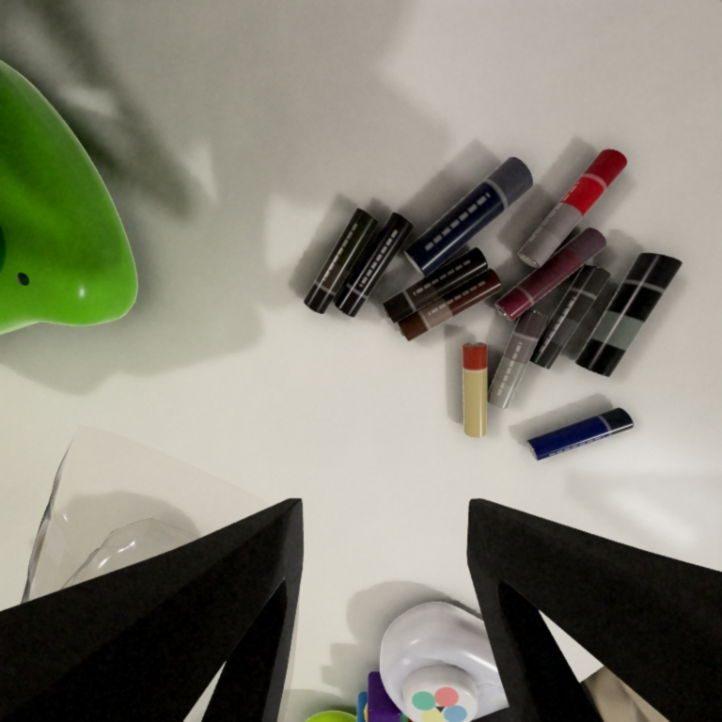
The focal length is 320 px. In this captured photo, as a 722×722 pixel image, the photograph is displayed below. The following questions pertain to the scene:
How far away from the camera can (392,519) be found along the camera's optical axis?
0.175 meters

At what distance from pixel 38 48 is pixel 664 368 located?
0.929 feet

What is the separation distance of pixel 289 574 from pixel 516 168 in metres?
0.135

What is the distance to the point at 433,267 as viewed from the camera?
0.123 meters

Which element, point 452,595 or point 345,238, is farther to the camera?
point 452,595

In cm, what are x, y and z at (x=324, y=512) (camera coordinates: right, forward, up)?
(-2.0, 17.6, -8.4)

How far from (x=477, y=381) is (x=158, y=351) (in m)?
0.148

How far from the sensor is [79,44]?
0.380ft

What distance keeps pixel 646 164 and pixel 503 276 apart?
0.207 feet

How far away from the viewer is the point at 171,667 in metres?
0.022

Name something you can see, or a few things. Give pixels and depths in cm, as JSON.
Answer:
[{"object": "beige battery", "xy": [472, 413], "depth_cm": 14.3}, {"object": "thick black battery", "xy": [627, 325], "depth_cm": 12.5}, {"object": "dark blue battery", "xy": [538, 446], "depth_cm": 14.8}]

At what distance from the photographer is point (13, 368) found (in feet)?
0.515

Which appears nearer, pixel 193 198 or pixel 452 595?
pixel 193 198

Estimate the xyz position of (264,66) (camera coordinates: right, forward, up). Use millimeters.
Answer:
(-35, 116, 107)

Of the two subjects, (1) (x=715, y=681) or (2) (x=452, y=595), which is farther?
(2) (x=452, y=595)

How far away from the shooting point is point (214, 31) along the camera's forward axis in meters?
0.113

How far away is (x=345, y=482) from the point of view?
0.169 m

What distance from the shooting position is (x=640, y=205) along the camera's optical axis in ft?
0.407
